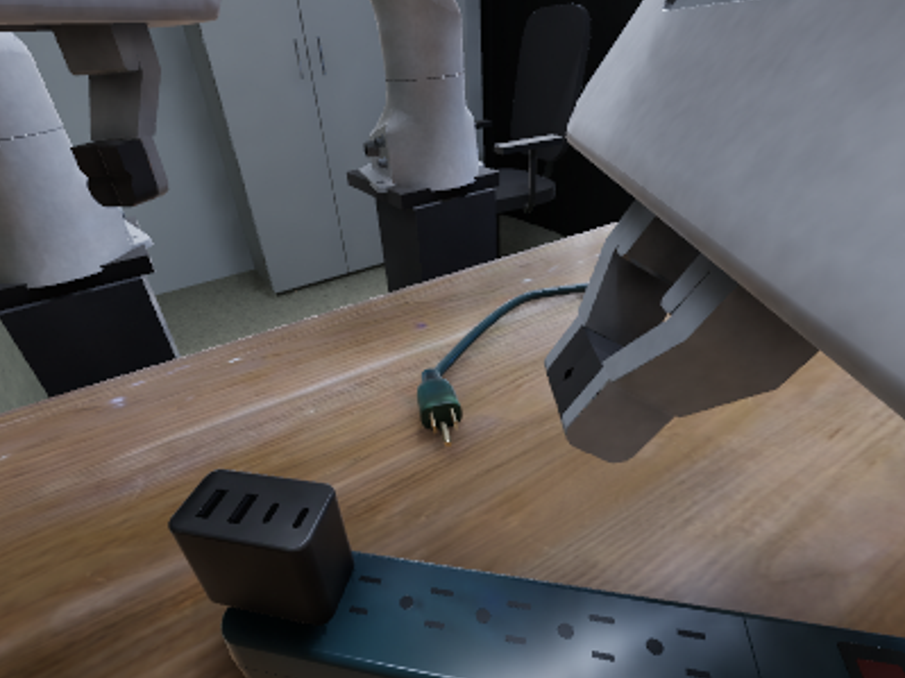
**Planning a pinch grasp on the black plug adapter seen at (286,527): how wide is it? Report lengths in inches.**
Around 2.6 inches.

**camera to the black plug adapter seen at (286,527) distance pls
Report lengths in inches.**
Around 6.5 inches.

